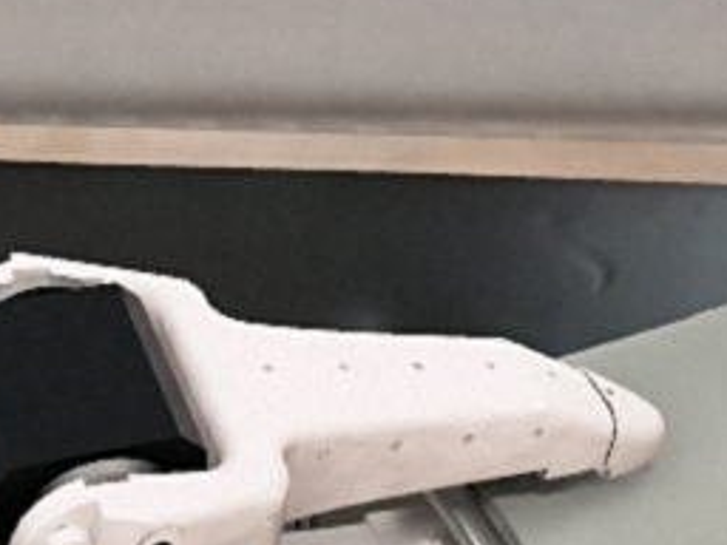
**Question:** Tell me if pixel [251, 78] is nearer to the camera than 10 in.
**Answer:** no

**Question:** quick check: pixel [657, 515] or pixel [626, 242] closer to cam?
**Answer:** pixel [657, 515]

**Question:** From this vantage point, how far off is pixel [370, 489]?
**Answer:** 8.6 in

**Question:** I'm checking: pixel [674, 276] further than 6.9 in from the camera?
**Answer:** yes

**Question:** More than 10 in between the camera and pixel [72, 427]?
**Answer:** no

